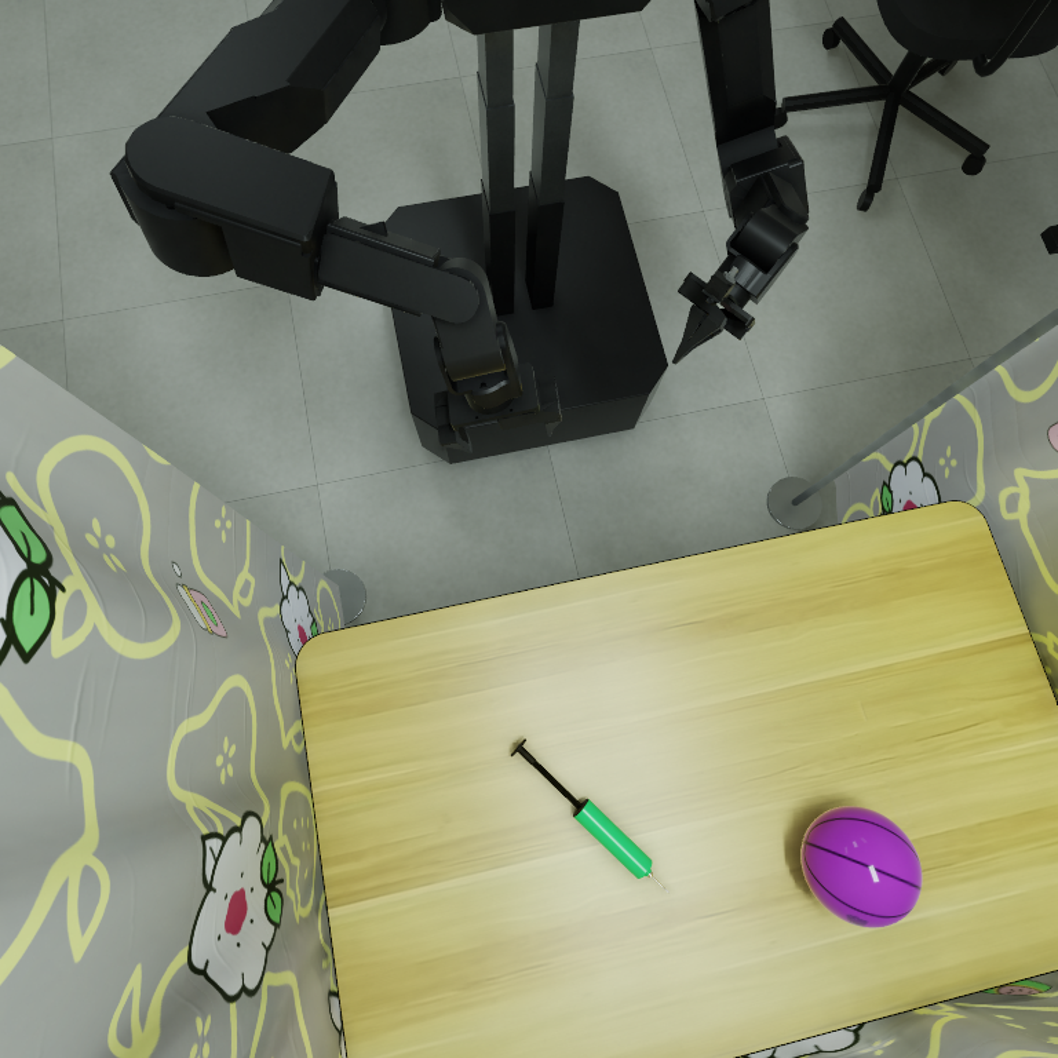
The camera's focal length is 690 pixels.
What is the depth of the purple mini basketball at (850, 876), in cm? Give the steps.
Physical size ≈ 12.9 cm
Opposite edges: (822, 905), (900, 827)
Size in the image = sqrt((900 - 822)^2 + (905 - 827)^2) = 110 px
Depth = focal length * physical size / size in the image = 690 * 12.9 / 110 = 80.9 cm
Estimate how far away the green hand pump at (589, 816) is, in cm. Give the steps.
Physical size ≈ 25.9 cm
Opposite edges: (517, 746), (668, 892)
Size in the image = sqrt((668 - 517)^2 + (892 - 746)^2) = 210 px
Depth = focal length * physical size / size in the image = 690 * 25.9 / 210 = 85.1 cm
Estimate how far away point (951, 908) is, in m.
0.884
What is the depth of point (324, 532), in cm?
173.9
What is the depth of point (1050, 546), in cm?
94.1
